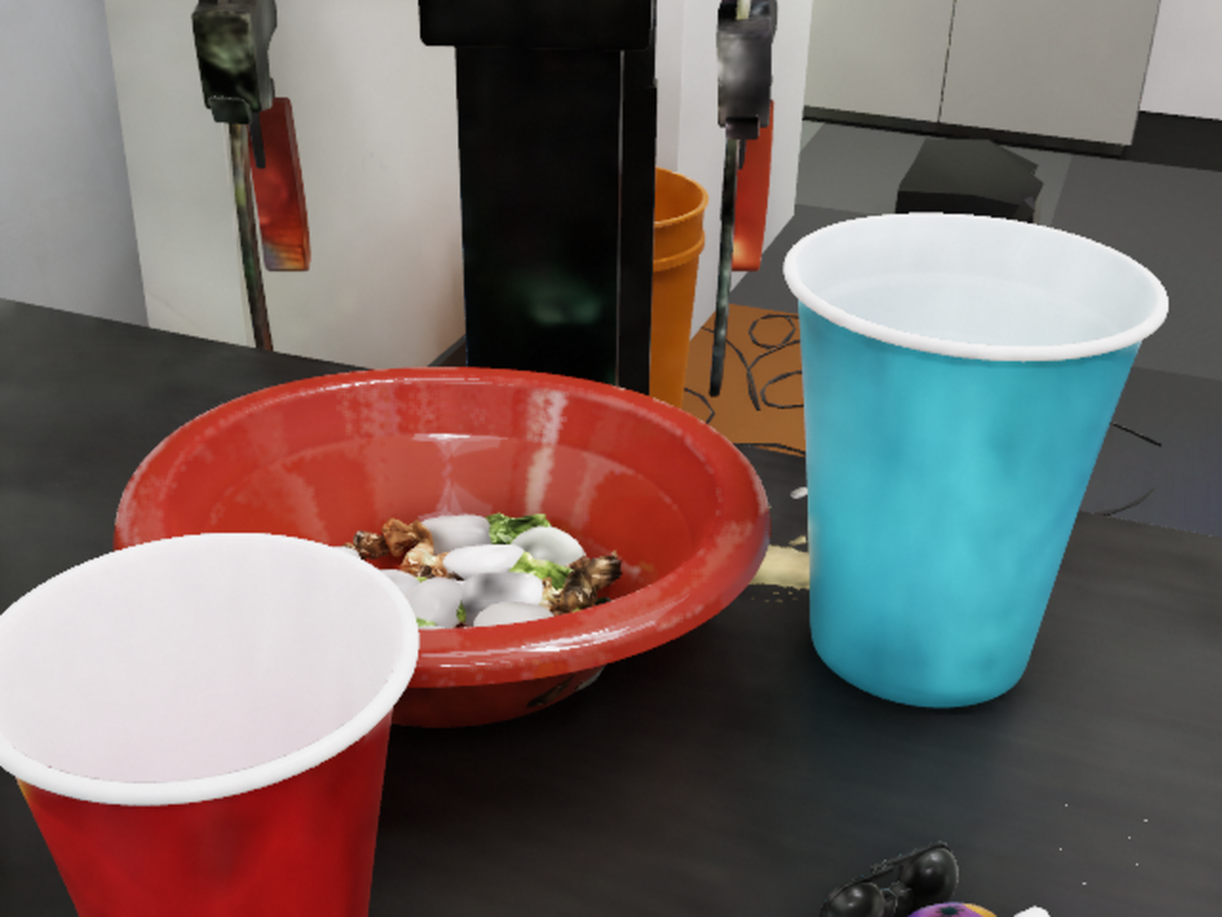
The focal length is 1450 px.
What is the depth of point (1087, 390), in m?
0.35
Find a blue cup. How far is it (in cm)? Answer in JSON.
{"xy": [1005, 348], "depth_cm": 33.2}
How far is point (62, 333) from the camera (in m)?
0.61
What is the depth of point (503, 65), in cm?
64.4
